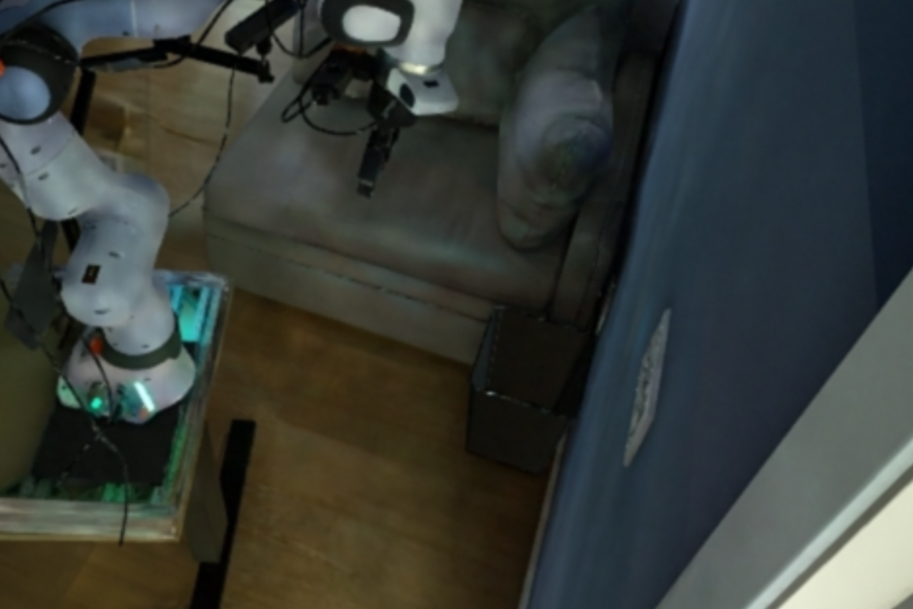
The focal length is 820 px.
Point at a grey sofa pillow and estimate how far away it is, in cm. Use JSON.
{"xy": [543, 174], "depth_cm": 198.3}
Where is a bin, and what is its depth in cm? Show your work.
Position in the image: (529, 369)
Edges: (501, 464), (549, 320)
Size in the image = sqrt((549 - 501)^2 + (464 - 320)^2) = 152 px
Actual size ≈ 40.4 cm
Distance from the camera = focal length * actual size / size in the image = 820 * 40.4 / 152 = 217.9 cm
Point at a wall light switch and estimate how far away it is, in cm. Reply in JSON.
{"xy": [656, 354], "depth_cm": 98.0}
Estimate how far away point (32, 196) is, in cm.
105.2
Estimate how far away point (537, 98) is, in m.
2.22
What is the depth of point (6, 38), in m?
0.86
